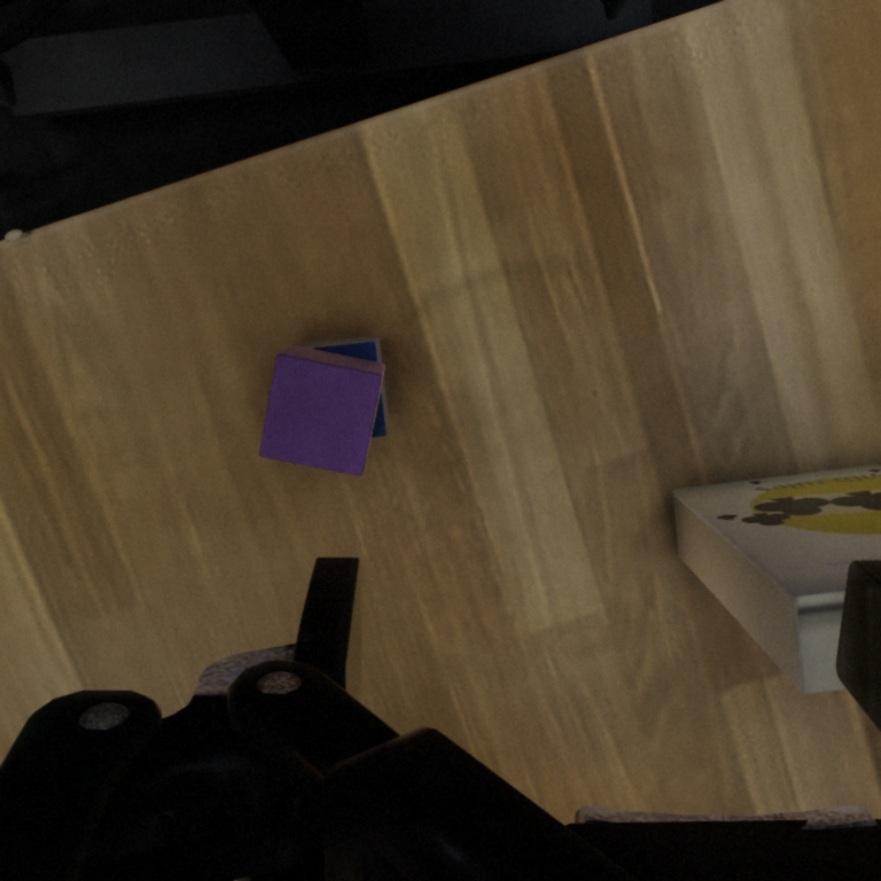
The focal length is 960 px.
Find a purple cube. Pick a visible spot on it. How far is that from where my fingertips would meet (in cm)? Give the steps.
Where the fingertips would meet: at (592, 587), depth ≈ 16.8 cm
Purple cube: at (305, 422), depth ≈ 23.0 cm
Ahead = object depth − fingertip depth = 23.0 − 16.8 = 6.2 cm
Right of the fingertips ≈ -5.9 cm
Down from the fingertips ≈ -3.0 cm
Distance = √(ahead² + right² + down²) = √(6.2² + (-5.9)² + (-3.0)²) = 9.1 cm
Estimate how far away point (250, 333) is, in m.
0.28
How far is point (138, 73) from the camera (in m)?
0.89
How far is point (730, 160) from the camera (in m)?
0.27
